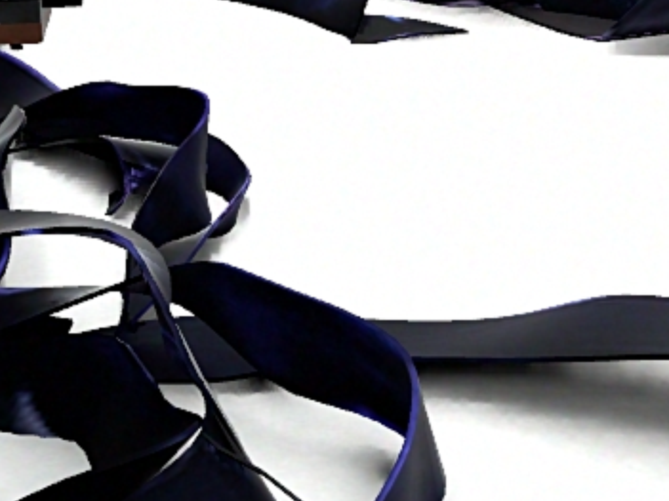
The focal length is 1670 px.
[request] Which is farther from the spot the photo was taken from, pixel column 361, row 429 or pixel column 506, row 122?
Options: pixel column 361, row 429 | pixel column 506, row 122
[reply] pixel column 506, row 122
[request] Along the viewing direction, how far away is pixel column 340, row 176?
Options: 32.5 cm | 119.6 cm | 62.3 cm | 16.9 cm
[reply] 62.3 cm
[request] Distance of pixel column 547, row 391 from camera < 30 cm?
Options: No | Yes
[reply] No
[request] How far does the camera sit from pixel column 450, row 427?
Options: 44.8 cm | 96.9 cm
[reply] 44.8 cm
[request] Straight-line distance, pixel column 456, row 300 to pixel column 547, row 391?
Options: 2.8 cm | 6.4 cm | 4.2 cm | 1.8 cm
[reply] 6.4 cm
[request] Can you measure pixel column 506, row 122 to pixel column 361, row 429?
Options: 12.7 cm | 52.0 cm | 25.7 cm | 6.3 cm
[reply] 25.7 cm
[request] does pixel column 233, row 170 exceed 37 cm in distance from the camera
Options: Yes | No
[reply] Yes
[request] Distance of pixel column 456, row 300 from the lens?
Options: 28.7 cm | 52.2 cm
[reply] 52.2 cm
